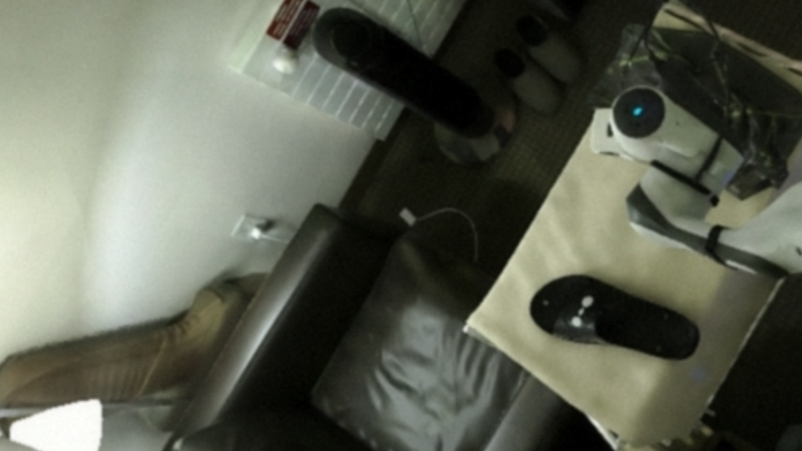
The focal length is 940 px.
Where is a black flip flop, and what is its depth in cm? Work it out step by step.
Location: (590, 309)
Endpoints: (533, 297), (699, 338)
Span in the image = √((699 - 533)² + (338 - 297)²) = 171 px
Physical span ≈ 30.0 cm
Distance = focal length · physical span / span in the image = 940 · 30.0 / 171 = 164.9 cm
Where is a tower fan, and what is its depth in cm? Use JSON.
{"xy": [364, 46], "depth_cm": 219.9}
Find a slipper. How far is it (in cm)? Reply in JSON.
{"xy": [529, 84], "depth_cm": 288.8}
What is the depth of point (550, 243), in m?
1.733
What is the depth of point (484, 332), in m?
1.732
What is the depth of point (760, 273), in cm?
109.3
